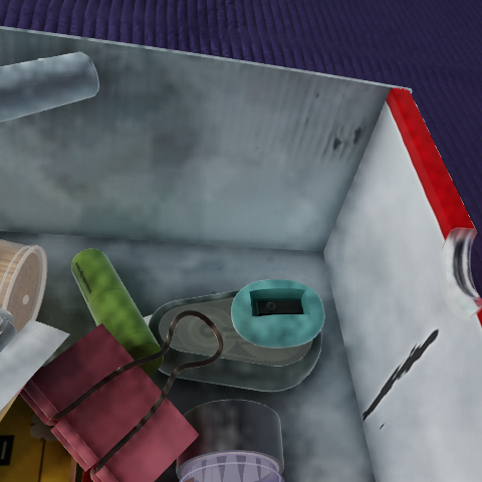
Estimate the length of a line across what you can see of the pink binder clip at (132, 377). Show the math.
True span ≈ 5.0 cm
Opposite edges: (92, 330), (189, 444)
Span in the image = √((189 - 92)² + (444 - 330)²) = 150 px
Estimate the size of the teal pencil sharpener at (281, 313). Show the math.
True span ≈ 3.9 cm
Opposite edges: (231, 313), (324, 313)
Span in the image = 324 - 231 = 93 px
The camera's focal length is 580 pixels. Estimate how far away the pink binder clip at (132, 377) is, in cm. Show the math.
Distance from the camera = focal length · true span / span in the image = 580 · 5.0 / 150 = 19.3 cm
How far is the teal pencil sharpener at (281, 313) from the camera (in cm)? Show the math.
Distance from the camera = focal length · true span / span in the image = 580 · 3.9 / 93 = 24.3 cm
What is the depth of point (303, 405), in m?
0.251
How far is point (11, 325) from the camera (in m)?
0.203
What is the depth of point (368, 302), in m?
0.254
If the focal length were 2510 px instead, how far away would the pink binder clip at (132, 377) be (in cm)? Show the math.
Distance from the camera = focal length · true span / span in the image = 2510 · 5.0 / 150 = 83.7 cm
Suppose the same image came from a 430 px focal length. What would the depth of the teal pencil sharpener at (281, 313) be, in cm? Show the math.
Distance from the camera = focal length · true span / span in the image = 430 · 3.9 / 93 = 18.0 cm
